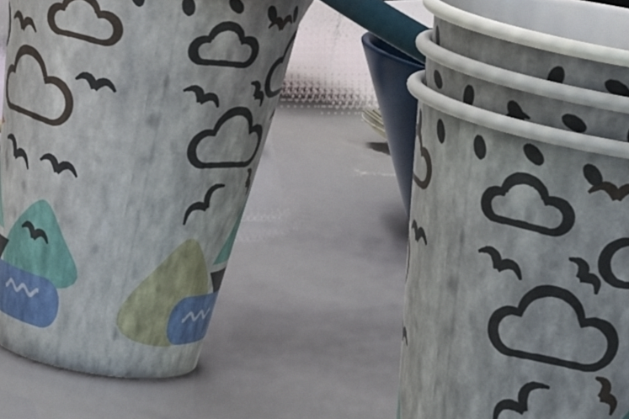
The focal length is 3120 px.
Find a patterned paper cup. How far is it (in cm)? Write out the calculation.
Position in the image: (86, 140)
Edges: (0, 140), (250, 190)
Apparent size = √((250 − 0)² + (190 − 140)²) = 255 px
True size ≈ 7.0 cm
Depth = focal length × true size / apparent size = 3120 × 7.0 / 255 = 85.6 cm
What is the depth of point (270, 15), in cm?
84.1
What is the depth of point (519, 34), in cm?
66.8
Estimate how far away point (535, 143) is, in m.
0.670
